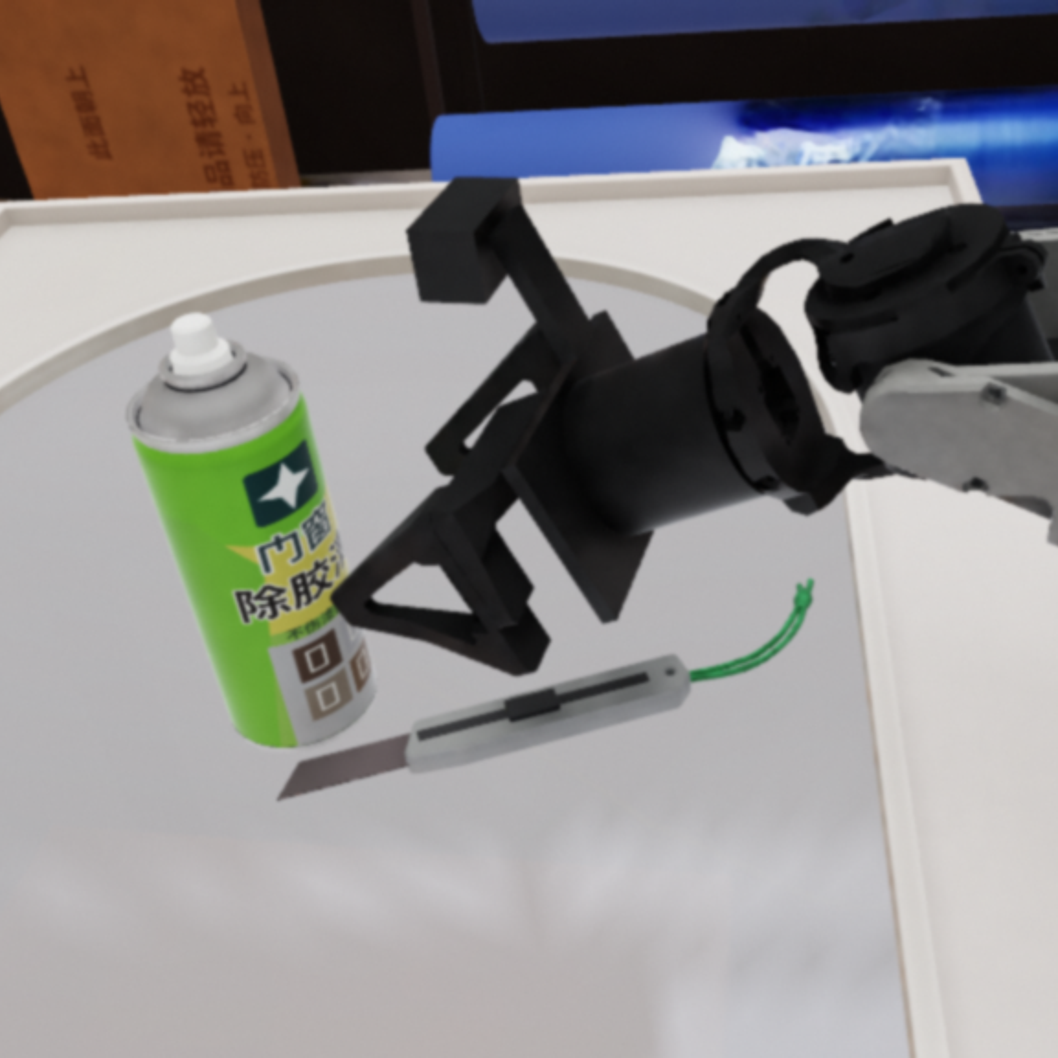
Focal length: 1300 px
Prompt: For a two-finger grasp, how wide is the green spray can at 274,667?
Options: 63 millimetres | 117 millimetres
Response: 63 millimetres

